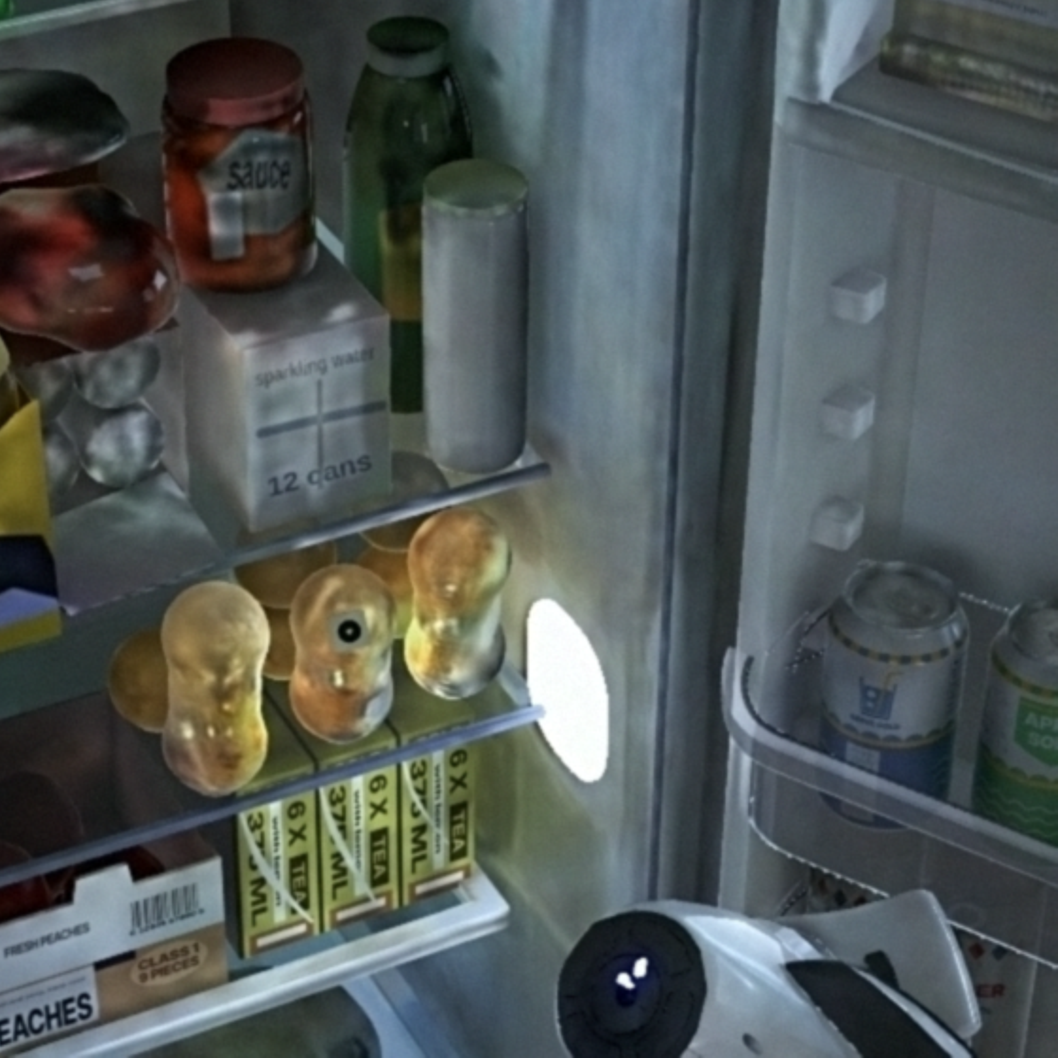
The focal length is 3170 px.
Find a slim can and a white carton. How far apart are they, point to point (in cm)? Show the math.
Slim can: at (486, 240), depth ~ 161.7 cm
White carton: at (307, 375), depth ~ 162.1 cm
Gap in the image plane ~ 11.4 cm
Depth gap = 162.1 - 161.7 = 0.4 cm
Total distance = sqrt(gap in the image plane**2 + depth gap**2) = sqrt(11.4**2 + 0.4**2) = 11.4 cm
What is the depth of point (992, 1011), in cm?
155.5
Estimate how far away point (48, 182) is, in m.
1.672
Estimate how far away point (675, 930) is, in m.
1.227
